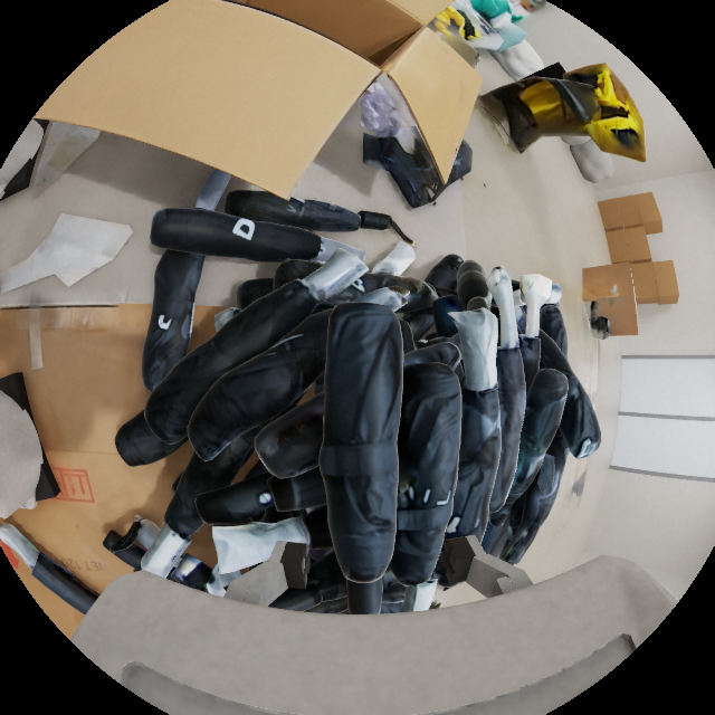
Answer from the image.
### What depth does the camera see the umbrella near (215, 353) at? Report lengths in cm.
23.4

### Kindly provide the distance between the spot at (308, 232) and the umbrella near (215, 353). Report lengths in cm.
20.9

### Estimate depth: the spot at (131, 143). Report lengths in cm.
23.6

